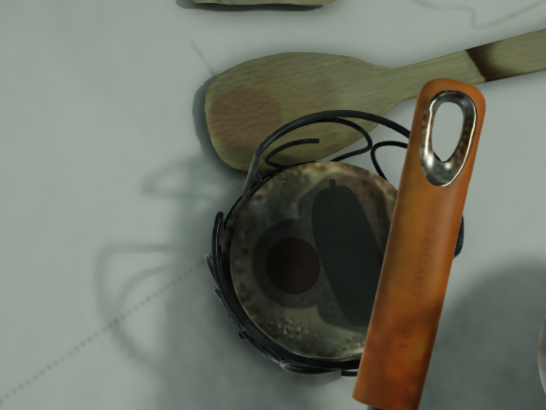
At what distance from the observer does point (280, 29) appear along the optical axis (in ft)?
2.037

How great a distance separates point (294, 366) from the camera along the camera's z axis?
0.565 meters

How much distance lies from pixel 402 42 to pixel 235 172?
0.121 metres

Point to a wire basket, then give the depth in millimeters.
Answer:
[219,223], 504 millimeters

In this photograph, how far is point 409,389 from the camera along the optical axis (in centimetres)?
44.9

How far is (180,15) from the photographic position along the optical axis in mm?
619

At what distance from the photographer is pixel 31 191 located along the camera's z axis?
58.9 centimetres

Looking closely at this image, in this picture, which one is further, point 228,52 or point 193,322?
point 228,52

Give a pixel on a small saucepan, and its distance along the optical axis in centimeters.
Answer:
[390,344], 44.6 centimeters

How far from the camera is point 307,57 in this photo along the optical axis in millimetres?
609

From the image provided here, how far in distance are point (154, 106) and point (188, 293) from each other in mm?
106

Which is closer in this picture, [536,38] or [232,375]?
[232,375]

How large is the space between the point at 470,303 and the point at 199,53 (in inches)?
7.94

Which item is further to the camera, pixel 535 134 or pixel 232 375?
pixel 535 134

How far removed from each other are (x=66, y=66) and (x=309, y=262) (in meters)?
0.179

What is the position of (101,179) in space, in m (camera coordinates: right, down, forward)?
(-0.093, -0.014, 0.593)

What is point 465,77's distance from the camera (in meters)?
0.614

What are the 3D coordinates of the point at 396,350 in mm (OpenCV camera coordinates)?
(50, 59, 446)

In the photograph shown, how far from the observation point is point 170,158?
1.964ft
